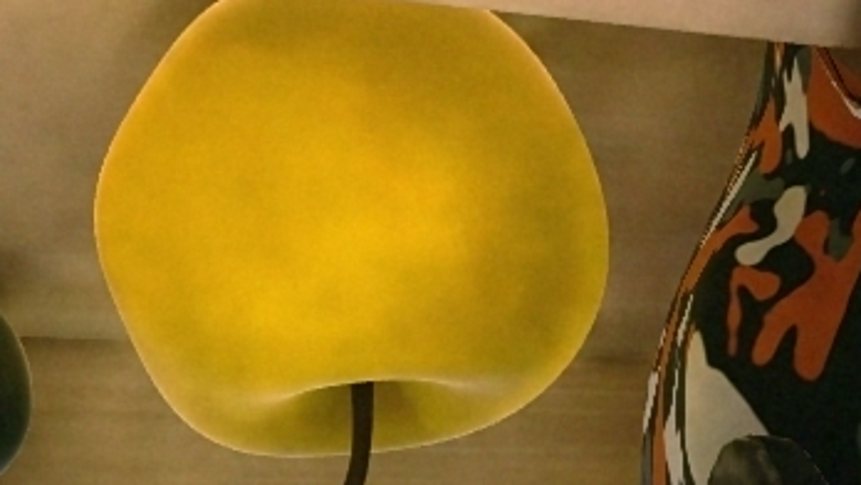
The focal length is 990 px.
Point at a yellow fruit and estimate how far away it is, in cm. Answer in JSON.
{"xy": [382, 290], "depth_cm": 11.9}
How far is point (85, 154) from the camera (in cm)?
20.8
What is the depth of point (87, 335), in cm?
28.8
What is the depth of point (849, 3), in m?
0.105
